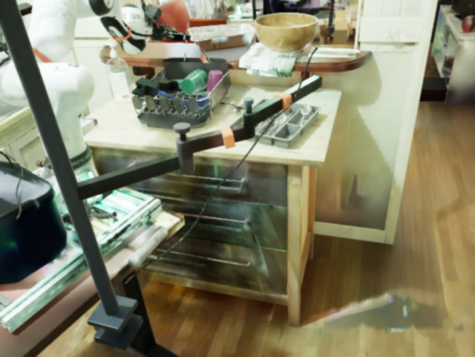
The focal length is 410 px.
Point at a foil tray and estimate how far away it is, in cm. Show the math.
Position in the image: (203, 35)
Edge pixels: (193, 37), (241, 31)
Size in the image = √((241 - 193)² + (37 - 31)²) = 48 px
Real size ≈ 23.5 cm
Depth = focal length · real size / size in the image = 410 · 23.5 / 48 = 200.7 cm
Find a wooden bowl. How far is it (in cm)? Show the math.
Position in the image: (277, 34)
Edge pixels: (255, 33), (315, 33)
Size in the image = 315 - 255 = 60 px
Real size ≈ 26.1 cm
Depth = focal length · real size / size in the image = 410 · 26.1 / 60 = 178.3 cm
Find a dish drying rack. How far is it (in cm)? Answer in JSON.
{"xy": [156, 116], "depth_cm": 172.3}
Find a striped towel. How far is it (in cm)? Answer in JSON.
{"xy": [263, 66], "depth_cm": 177.8}
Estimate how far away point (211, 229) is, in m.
1.73
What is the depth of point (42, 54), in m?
1.07
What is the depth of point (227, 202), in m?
1.63
